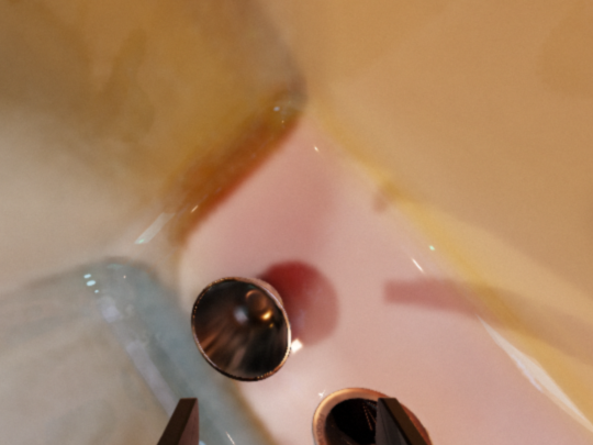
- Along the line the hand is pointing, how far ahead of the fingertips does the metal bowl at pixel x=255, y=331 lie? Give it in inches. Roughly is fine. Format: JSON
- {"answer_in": 5}
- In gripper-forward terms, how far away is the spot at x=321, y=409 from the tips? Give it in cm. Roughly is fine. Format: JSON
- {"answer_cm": 12}
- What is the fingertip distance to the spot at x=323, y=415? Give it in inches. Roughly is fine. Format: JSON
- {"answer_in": 7}
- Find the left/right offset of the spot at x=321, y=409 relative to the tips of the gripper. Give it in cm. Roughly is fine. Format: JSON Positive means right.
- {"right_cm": 5}
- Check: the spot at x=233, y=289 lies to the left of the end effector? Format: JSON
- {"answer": true}
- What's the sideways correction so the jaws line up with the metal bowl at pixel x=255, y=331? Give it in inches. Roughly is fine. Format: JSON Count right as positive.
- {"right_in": -1}
